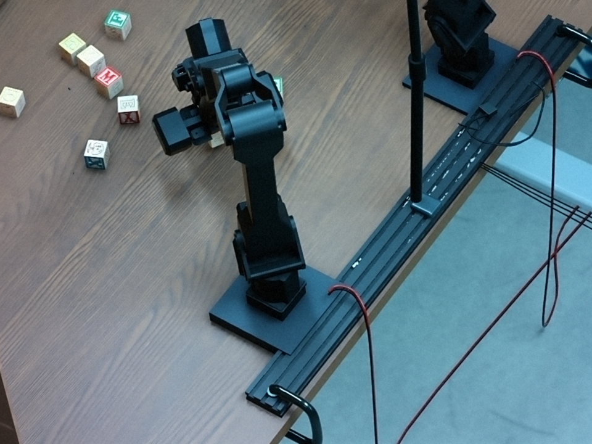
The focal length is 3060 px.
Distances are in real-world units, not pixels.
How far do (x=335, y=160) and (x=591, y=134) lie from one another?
103.6 cm

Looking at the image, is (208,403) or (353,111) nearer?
(208,403)

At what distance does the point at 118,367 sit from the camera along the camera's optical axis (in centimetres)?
430.3

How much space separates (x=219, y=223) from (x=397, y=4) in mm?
482

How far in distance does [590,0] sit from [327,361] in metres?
0.756

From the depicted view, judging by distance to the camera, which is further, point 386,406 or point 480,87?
point 386,406

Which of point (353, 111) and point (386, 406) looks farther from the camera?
point (386, 406)

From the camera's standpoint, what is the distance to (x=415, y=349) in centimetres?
517.0

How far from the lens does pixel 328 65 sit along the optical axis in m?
4.602

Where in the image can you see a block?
(15,101)

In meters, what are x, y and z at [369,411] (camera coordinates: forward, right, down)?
(5.103, 0.122, 0.317)

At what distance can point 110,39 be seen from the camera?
15.310 ft

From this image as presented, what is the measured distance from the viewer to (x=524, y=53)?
4.527 m

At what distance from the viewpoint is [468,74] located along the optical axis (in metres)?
4.521

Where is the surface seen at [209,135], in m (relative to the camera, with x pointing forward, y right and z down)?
(4.421, -0.125, -0.125)

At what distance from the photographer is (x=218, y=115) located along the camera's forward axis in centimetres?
401.0

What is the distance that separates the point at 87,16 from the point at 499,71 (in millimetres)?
646

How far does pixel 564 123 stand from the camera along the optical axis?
5.436 metres
